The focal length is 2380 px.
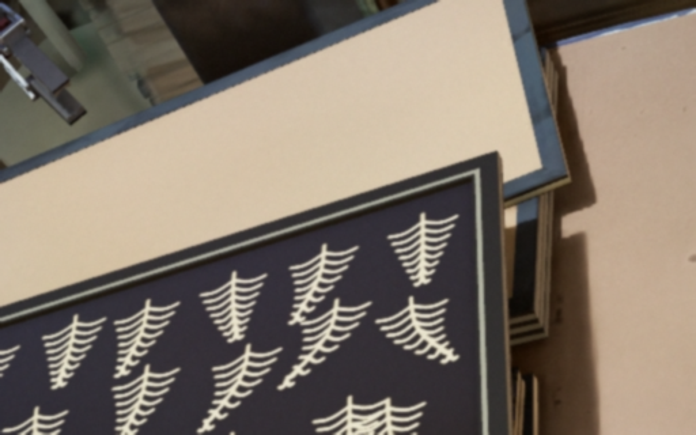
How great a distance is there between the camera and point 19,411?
186.3cm

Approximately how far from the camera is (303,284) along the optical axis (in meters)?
1.825

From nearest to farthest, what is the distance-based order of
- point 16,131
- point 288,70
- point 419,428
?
point 419,428, point 288,70, point 16,131

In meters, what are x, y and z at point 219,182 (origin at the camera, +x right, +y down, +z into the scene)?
(-0.113, -0.031, 2.097)

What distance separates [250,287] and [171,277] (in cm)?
8.2

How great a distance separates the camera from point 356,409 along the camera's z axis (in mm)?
1705

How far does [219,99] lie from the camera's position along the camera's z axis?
2.184 m

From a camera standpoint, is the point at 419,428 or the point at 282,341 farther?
the point at 282,341

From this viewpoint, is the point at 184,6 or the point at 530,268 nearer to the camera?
the point at 530,268

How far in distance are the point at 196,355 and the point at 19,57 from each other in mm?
525

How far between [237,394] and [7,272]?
1.438ft

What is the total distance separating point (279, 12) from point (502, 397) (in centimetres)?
74.4

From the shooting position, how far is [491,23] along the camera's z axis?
209.1 centimetres

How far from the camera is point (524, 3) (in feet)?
6.854

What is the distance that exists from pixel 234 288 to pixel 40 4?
2.083 meters

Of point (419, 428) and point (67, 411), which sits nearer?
point (419, 428)

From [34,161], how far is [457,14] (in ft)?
1.409

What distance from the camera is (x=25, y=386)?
6.172 feet

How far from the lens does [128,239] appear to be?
209.6 cm

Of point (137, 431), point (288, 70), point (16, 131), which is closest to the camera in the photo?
point (137, 431)

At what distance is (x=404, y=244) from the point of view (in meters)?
1.808

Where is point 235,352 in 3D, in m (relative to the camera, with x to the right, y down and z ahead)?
(-0.085, 0.103, 1.803)

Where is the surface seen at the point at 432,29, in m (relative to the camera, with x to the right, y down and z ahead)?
(0.076, -0.168, 2.121)
